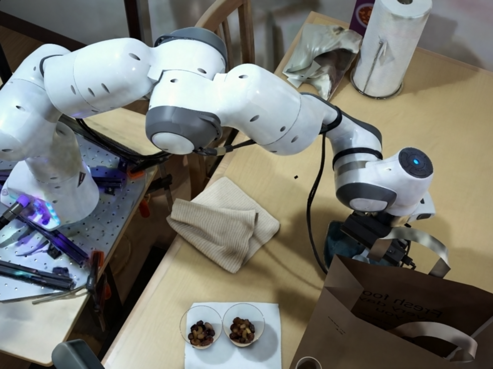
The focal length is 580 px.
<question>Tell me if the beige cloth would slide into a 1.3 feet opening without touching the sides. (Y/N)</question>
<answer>Y.</answer>
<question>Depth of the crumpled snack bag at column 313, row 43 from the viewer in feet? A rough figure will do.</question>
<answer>5 feet.</answer>
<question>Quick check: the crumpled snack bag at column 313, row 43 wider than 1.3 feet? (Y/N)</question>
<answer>N.</answer>
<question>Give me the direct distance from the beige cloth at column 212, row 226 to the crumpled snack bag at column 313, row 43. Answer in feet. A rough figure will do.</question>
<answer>2 feet.</answer>
